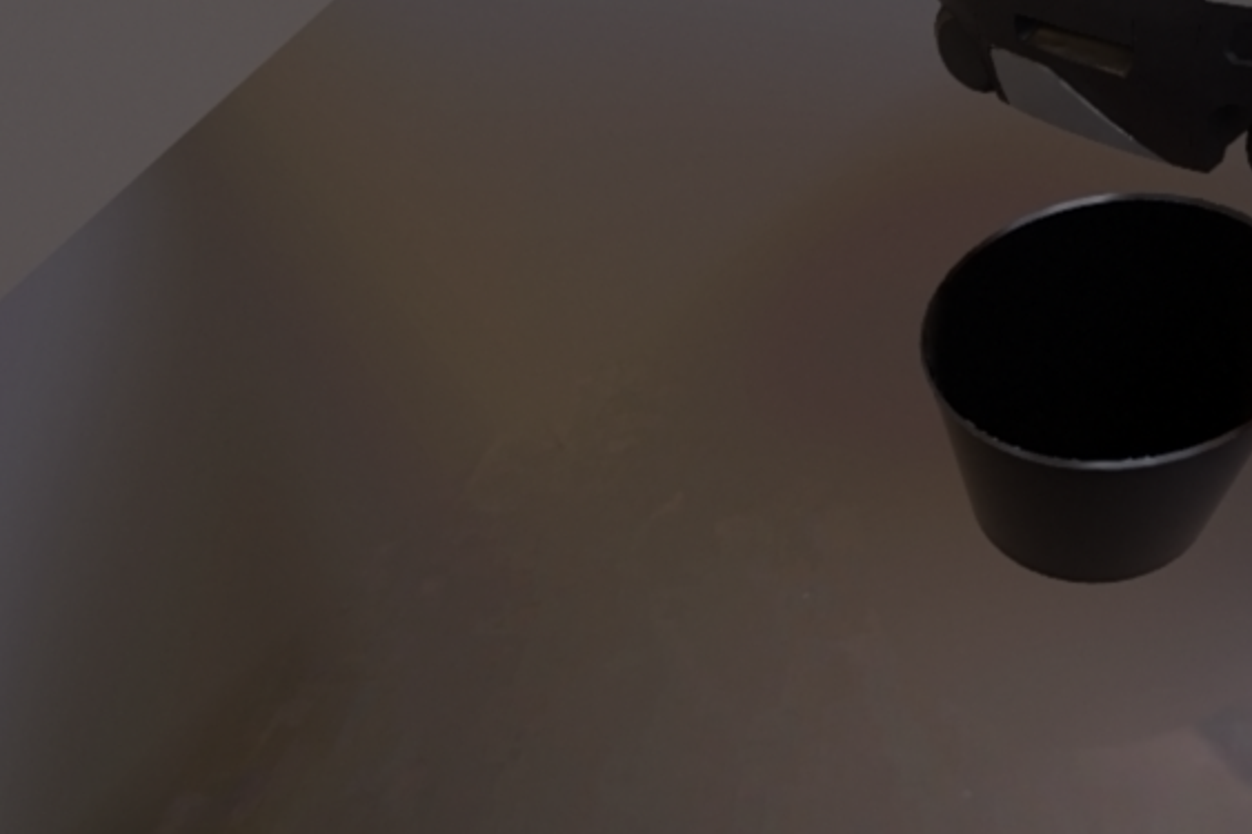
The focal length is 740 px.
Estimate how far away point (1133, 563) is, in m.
0.68
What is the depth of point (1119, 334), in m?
0.73
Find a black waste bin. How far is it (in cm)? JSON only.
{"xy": [1092, 374], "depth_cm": 78.9}
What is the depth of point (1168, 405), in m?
0.76
